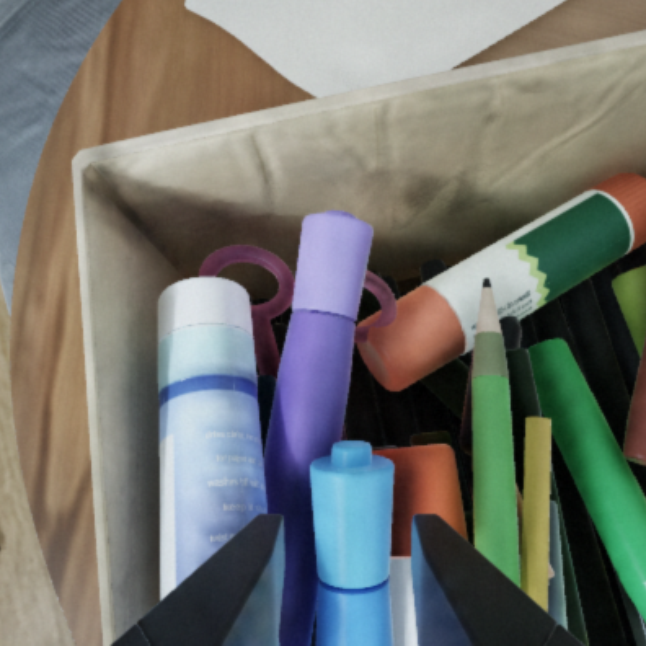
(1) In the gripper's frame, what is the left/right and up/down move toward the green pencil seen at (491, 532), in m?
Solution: Move the gripper 0.032 m to the right and 0.020 m down.
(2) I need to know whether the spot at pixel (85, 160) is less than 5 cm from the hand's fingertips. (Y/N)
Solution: N
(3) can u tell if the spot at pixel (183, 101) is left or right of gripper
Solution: Left.
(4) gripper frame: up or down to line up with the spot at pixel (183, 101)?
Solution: In the gripper's frame, pointing straight at the spot at pixel (183, 101) requires the gripper to move up.
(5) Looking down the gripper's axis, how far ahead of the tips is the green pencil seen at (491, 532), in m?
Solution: About 0.034 m.
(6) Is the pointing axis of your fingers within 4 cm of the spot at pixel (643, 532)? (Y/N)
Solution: N
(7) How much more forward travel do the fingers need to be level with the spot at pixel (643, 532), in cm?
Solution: Around 5.1 cm to go.
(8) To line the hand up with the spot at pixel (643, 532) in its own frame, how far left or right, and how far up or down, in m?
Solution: In the gripper frame, pointing the fingers straight at the spot at pixel (643, 532) calls for a shift of 0.074 m to the right and 0.031 m down.
